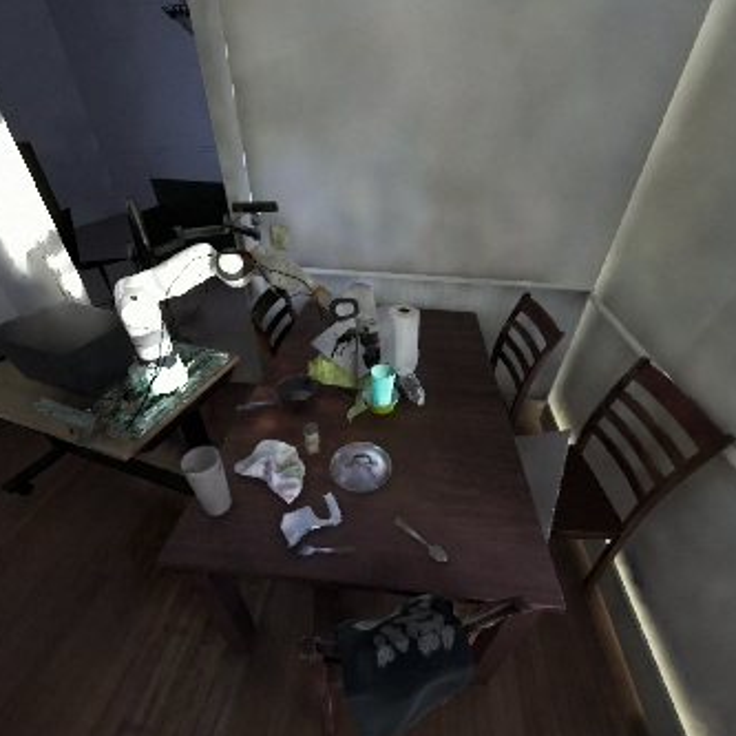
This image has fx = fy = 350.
Hey, how wide's the metal pot lid seen at (363, 471) in cm?
=> ~19.4 centimeters
depth of the chair seen at (589, 511)
Give it in cm.
=> ~134.5 centimeters
